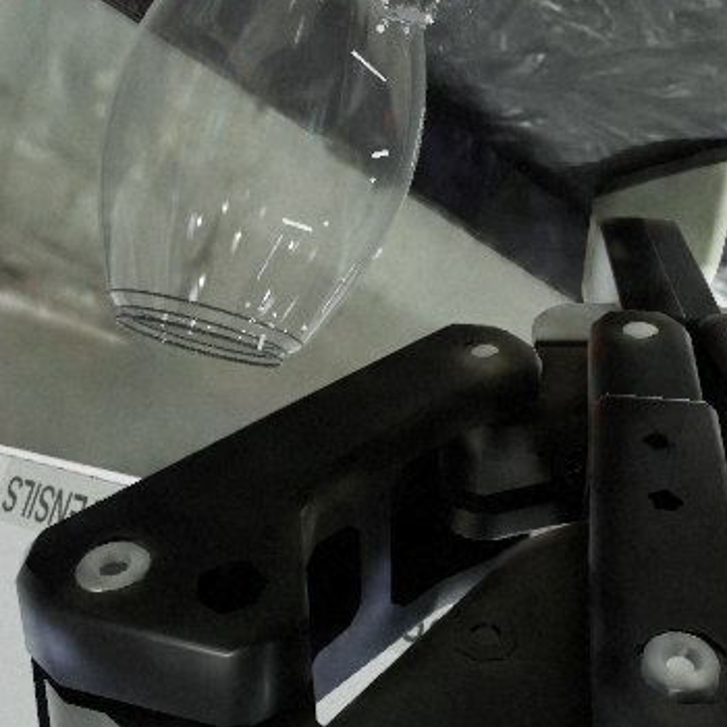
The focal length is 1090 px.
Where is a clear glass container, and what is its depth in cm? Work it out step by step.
Pixel: (285, 187)
Endpoints: (113, 83), (415, 169)
Size in the image = sqrt((415 - 113)^2 + (169 - 83)^2) = 314 px
True size ≈ 23.2 cm
Depth = focal length * true size / size in the image = 1090 * 23.2 / 314 = 80.5 cm
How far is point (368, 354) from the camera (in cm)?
116.9
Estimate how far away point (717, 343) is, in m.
0.124
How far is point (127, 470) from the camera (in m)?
0.927
